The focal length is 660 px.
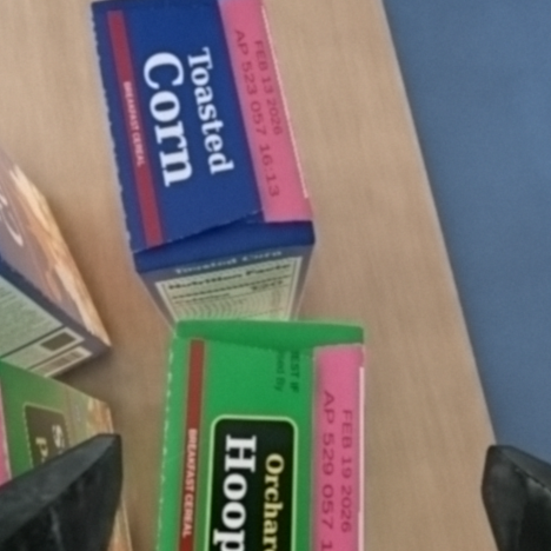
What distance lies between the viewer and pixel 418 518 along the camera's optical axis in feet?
0.818

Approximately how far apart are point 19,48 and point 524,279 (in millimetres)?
261

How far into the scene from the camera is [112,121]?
162 millimetres

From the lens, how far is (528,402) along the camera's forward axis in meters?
0.308

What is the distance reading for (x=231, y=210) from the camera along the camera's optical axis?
6.11 inches

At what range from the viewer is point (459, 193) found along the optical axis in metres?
0.337

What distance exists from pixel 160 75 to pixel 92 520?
0.112 m

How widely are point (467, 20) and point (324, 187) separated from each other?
150mm

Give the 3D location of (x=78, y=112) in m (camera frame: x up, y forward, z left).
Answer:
(0.071, 0.295, 0.087)

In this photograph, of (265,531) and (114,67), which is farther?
(114,67)

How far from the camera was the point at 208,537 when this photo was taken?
0.134 m

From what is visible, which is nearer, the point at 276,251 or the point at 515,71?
the point at 276,251

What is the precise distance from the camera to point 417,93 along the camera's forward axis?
13.88 inches

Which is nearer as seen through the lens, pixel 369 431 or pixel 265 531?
pixel 265 531

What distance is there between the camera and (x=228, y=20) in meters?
0.171

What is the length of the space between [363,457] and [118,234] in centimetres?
17.2

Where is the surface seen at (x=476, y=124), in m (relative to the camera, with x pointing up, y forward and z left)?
(0.078, 0.349, -0.104)
